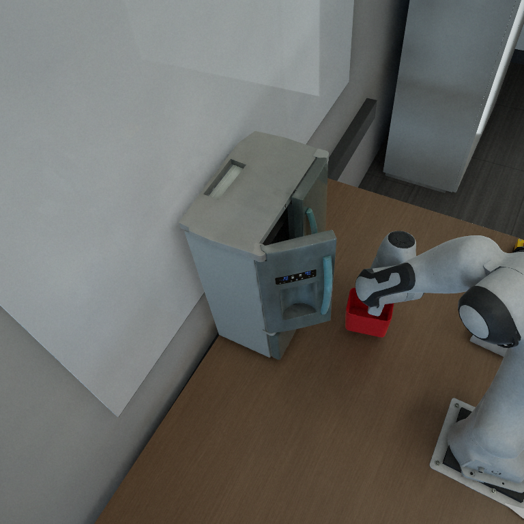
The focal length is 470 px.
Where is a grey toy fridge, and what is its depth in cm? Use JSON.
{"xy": [243, 240], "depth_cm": 108.5}
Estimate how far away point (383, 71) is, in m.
2.543
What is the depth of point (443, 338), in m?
1.509
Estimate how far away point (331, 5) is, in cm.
160.2
